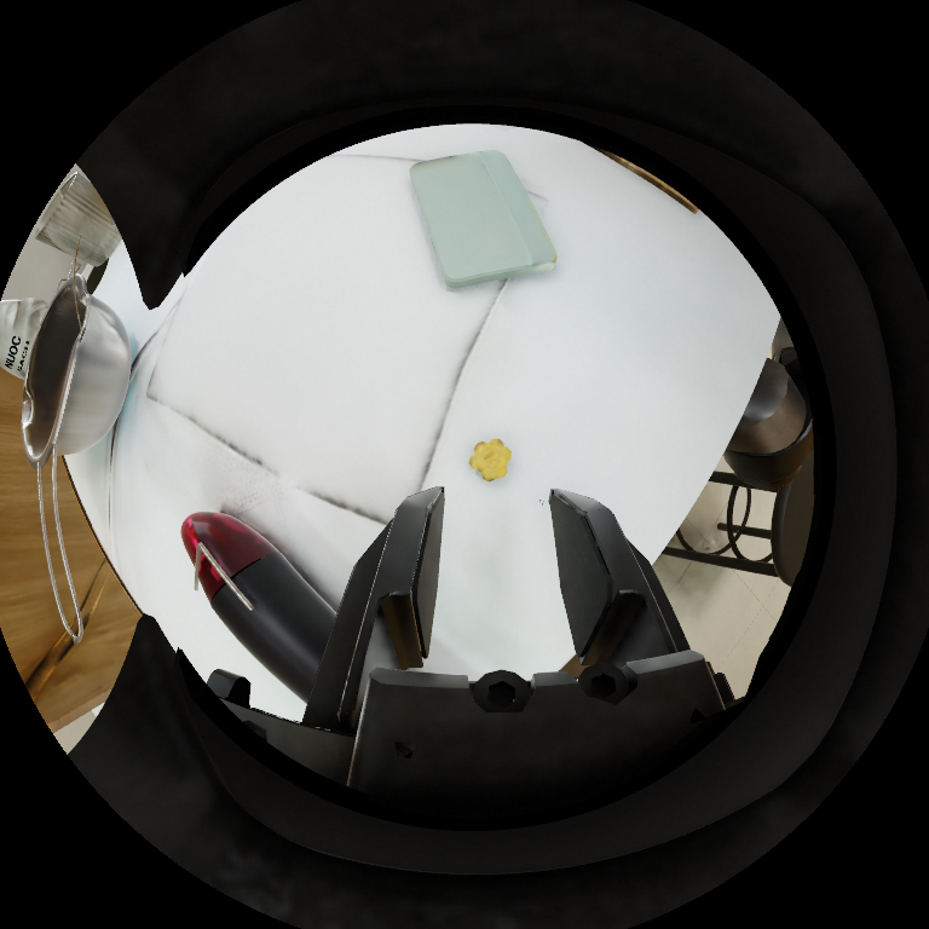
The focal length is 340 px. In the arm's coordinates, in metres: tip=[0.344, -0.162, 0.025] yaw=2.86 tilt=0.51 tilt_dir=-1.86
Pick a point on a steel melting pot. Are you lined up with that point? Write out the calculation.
Steel melting pot: pixel (94, 407)
Spot straight below the gripper: (491, 486)
Gap right in the picture ≈ -0.226 m
Gap up in the picture ≈ 0.040 m
Picture right, in the arm's axes = (cos(yaw), sin(yaw)) = (cos(2.86), sin(2.86)) = (-0.961, 0.278)
Picture up, in the arm's axes = (-sin(yaw), cos(yaw)) = (-0.278, -0.961)
Move = gap right × picture right + gap up × picture up = -0.226 × (-0.961, 0.278) + 0.040 × (-0.278, -0.961) = (0.206, -0.101) m
Goal = tip + move = (0.344, -0.162) + (0.206, -0.101) = (0.550, -0.263) m
Length of the move = √(0.206² + (-0.101)²) = 0.229 m
Lined up (within 0.02 m)? 0.229 ≥ 0.02, so no
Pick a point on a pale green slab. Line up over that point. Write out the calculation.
Pale green slab: pixel (474, 249)
Spot straight below the gripper: (491, 486)
Gap right in the picture ≈ -0.007 m
Gap up in the picture ≈ 0.108 m
Picture right, in the arm's axes = (cos(yaw), sin(yaw)) = (cos(2.86), sin(2.86)) = (-0.961, 0.278)
Picture up, in the arm's axes = (-sin(yaw), cos(yaw)) = (-0.278, -0.961)
Move = gap right × picture right + gap up × picture up = -0.007 × (-0.961, 0.278) + 0.108 × (-0.278, -0.961) = (-0.023, -0.106) m
Goal = tip + move = (0.344, -0.162) + (-0.023, -0.106) = (0.321, -0.268) m
Length of the move = √((-0.023)² + (-0.106)²) = 0.108 m
Already lined up (within 0.02 m)? 0.108 ≥ 0.02, so no
